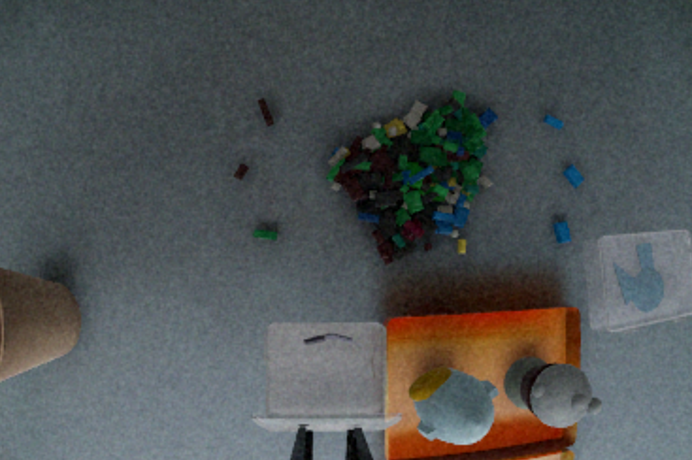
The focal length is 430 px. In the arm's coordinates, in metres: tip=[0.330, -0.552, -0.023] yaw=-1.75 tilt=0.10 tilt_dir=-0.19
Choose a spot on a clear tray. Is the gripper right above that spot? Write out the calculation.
Clear tray: at (619, 272)
Spot straight below the gripper: (328, 430)
Error right in the picture ≈ 0.187 m
Error up in the picture ≈ 0.087 m
Picture right, in the arm's axes = (cos(yaw), sin(yaw)) = (cos(-1.75), sin(-1.75)) = (-0.178, -0.984)
Picture up, in the arm's axes = (-sin(yaw), cos(yaw)) = (0.984, -0.178)
Move = error right * picture right + error up * picture up = 0.187 * (-0.178, -0.984) + 0.087 * (0.984, -0.178) = (0.052, -0.199) m
Goal = tip + move = (0.330, -0.552) + (0.052, -0.199) = (0.382, -0.751) m
Distance to move = sqrt(0.052^2 + (-0.199)^2) = 0.206 m
Lined up (within 0.02 m)? 0.206 >= 0.02, so no
